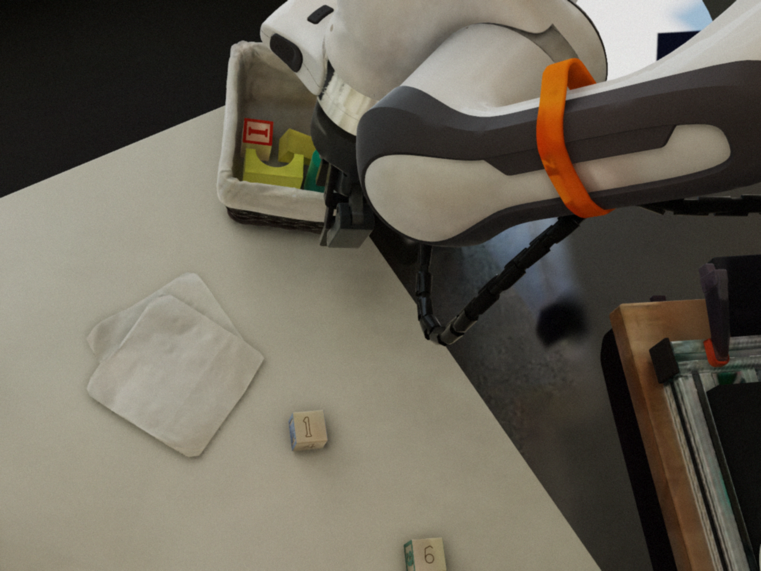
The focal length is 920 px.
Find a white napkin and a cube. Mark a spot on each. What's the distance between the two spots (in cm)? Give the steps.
White napkin: pixel (193, 388), depth ~ 86.8 cm
Cube: pixel (310, 433), depth ~ 85.0 cm
Offset across the image ~ 11.9 cm
Depth offset = 86.8 - 85.0 = 1.8 cm
Total distance = sqrt(offset across the image**2 + depth offset**2) = sqrt(11.9**2 + 1.8**2) = 12.0 cm
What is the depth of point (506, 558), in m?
0.873
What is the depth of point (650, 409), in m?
0.958
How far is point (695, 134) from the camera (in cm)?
40.4
